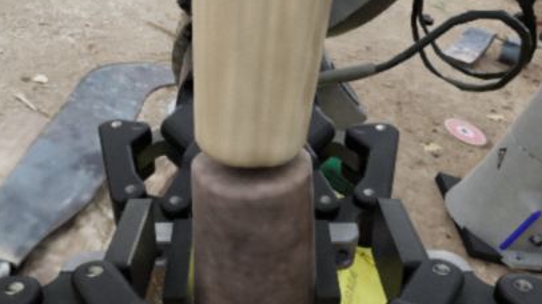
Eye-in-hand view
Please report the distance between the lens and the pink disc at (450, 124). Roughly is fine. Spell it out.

one hundred eight centimetres

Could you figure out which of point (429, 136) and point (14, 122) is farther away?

point (429, 136)

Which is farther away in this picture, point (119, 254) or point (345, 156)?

point (345, 156)

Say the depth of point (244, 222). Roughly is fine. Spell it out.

sixteen centimetres

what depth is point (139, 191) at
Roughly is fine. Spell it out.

twenty-one centimetres

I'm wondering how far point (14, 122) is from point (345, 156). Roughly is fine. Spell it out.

thirty-four centimetres

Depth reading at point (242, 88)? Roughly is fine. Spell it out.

fourteen centimetres

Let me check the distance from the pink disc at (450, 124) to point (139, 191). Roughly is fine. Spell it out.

ninety-six centimetres

